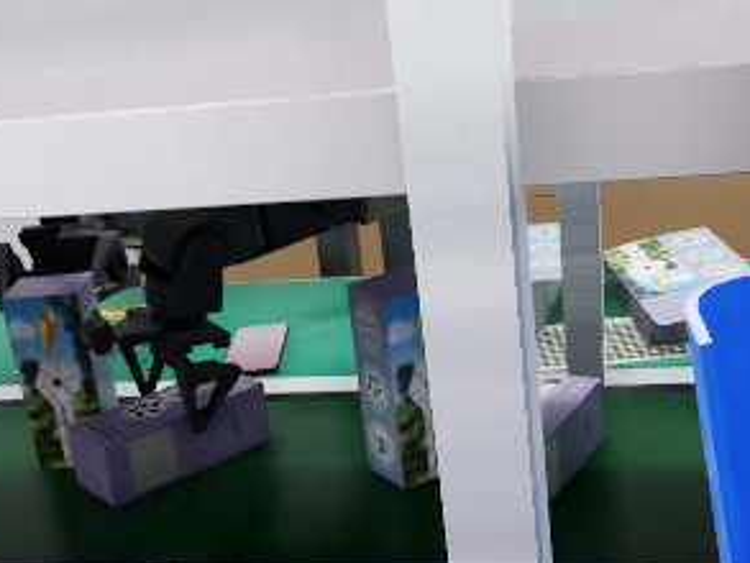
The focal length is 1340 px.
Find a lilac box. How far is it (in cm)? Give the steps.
Position in the image: (126, 469)
Edge pixels: (74, 473), (265, 398)
Size in the image = sqrt((265 - 74)^2 + (473 - 398)^2) = 205 px
Real size: about 21.0 cm
Distance = focal length * real size / size in the image = 1340 * 21.0 / 205 = 137.3 cm
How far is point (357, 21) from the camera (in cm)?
55.5
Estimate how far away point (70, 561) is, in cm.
123.1
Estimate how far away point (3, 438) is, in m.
1.506
